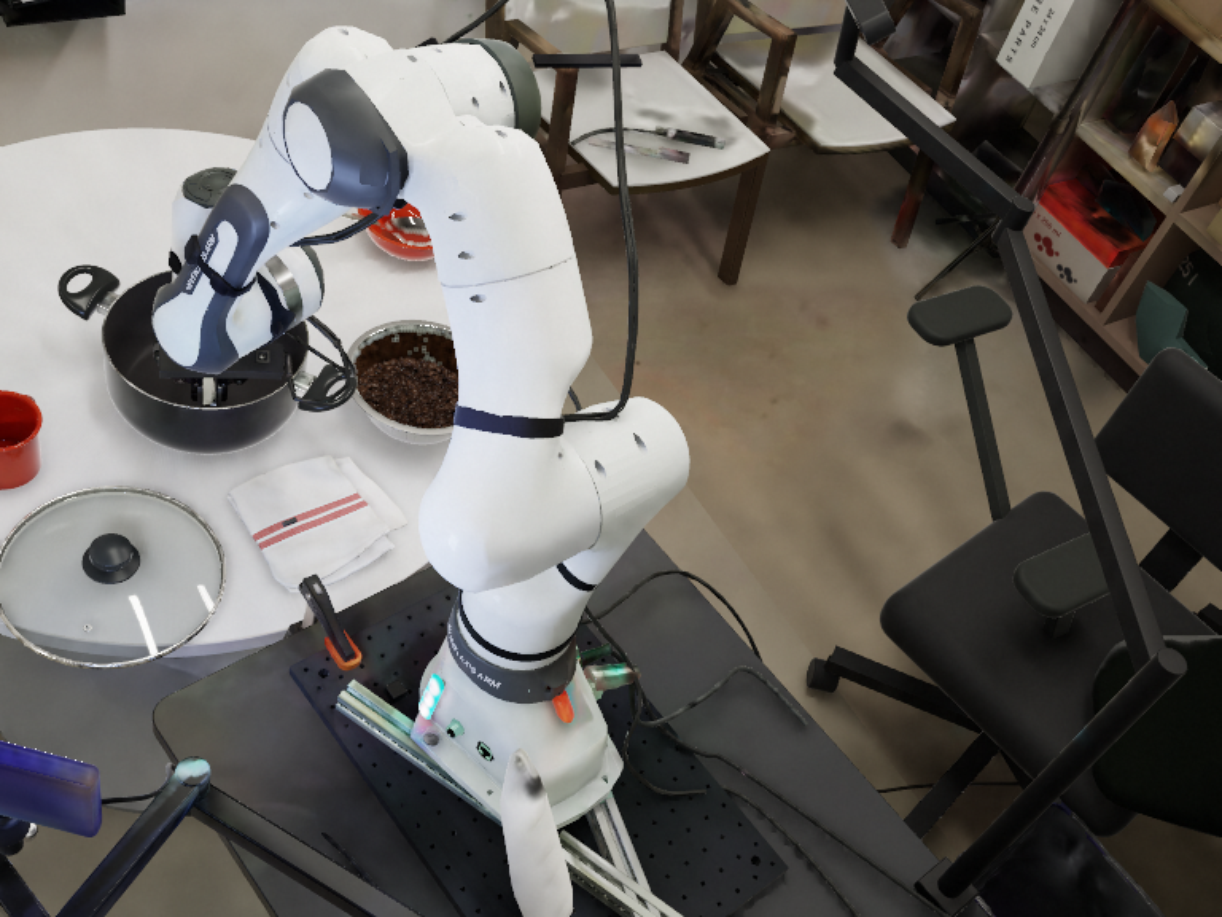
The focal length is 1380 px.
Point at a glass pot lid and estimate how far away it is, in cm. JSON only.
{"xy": [110, 596], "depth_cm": 151.1}
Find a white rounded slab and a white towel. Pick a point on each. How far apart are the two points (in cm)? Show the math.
White rounded slab: at (532, 876), depth ~ 123.6 cm
White towel: at (346, 511), depth ~ 167.9 cm
Offset across the image ~ 39.8 cm
Depth offset = 167.9 - 123.6 = 44.3 cm
Straight-line distance = sqrt(offset across the image**2 + depth offset**2) = sqrt(39.8**2 + 44.3**2) = 59.6 cm
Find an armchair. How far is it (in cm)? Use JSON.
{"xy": [653, 83], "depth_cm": 307.1}
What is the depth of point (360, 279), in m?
1.964
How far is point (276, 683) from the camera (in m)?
1.411
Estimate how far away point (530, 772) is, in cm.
121.4
